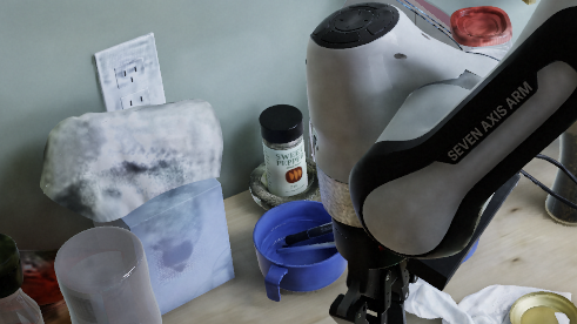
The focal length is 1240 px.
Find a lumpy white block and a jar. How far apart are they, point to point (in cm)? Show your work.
Lumpy white block: at (78, 164), depth ≈ 124.0 cm
Jar: at (288, 183), depth ≈ 143.8 cm
Offset in the image plane ≈ 20.0 cm
Depth offset = 143.8 - 124.0 = 19.8 cm
Distance = √(offset in the image plane² + depth offset²) = √(20.0² + 19.8²) = 28.1 cm
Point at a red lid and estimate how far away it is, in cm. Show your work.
Position in the image: (495, 32)
Opposite edges: (450, 29), (510, 23)
Apparent span = √((510 - 450)² + (29 - 23)²) = 60 px
Physical span ≈ 6.7 cm
Depth = focal length · physical span / apparent span = 1240 · 6.7 / 60 = 138.5 cm
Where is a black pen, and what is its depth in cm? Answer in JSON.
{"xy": [320, 233], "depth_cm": 137.5}
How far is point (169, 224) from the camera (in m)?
1.27
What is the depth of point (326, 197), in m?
1.03
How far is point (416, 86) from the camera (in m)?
0.94
